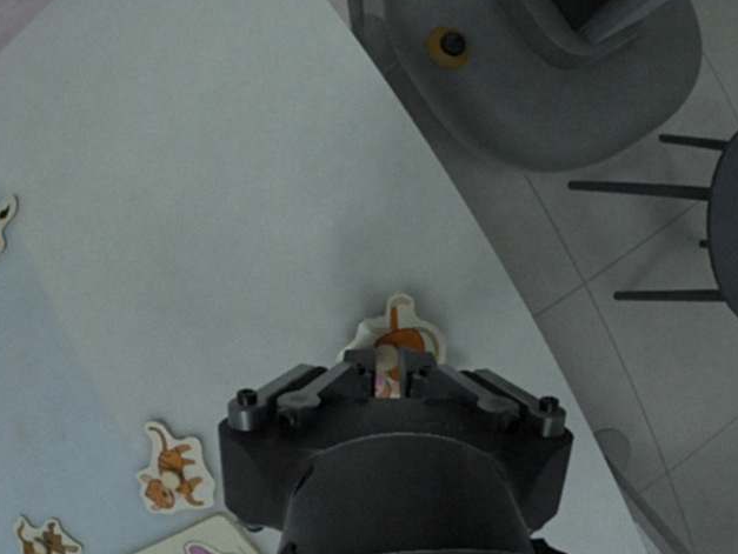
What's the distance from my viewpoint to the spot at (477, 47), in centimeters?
Its depth is about 69.2cm.
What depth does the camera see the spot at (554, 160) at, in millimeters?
742mm from the camera.
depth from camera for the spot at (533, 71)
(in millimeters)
About 692mm.
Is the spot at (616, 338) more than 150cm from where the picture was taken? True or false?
false
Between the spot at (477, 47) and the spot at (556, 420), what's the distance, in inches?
Just about 27.8in.
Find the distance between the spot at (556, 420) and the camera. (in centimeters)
Somewhere near 11.4cm.
